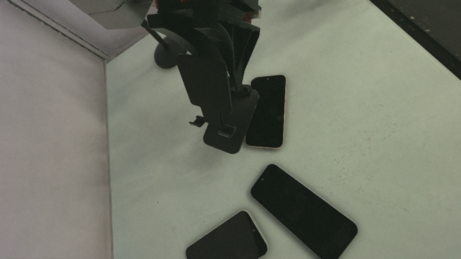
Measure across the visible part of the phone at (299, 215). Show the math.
Physical size ≈ 7.1 cm
Endpoints: (289, 230), (316, 193)
Size in pixels = √((316 − 289)² + (230 − 193)²) = 46 px
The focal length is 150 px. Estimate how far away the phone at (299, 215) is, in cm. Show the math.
Depth = focal length × physical size / size in pixels = 150 × 7.1 / 46 = 23.2 cm
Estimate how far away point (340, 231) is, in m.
0.210
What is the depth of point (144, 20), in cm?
34.5
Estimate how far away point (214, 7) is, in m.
0.103
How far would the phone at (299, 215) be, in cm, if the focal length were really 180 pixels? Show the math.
Depth = focal length × physical size / size in pixels = 180 × 7.1 / 46 = 27.8 cm
